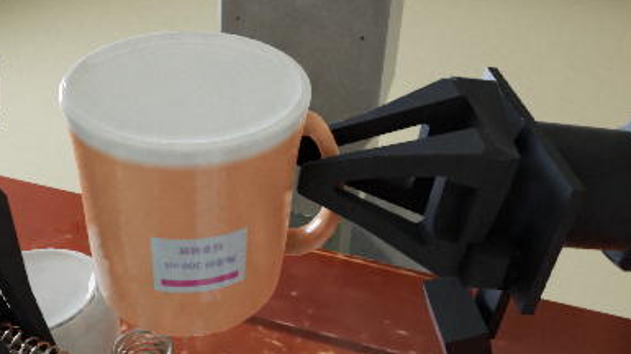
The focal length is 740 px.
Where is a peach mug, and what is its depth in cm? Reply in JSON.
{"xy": [222, 164], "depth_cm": 26.2}
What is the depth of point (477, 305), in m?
0.384
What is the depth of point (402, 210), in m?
1.251
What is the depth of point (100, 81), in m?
0.297
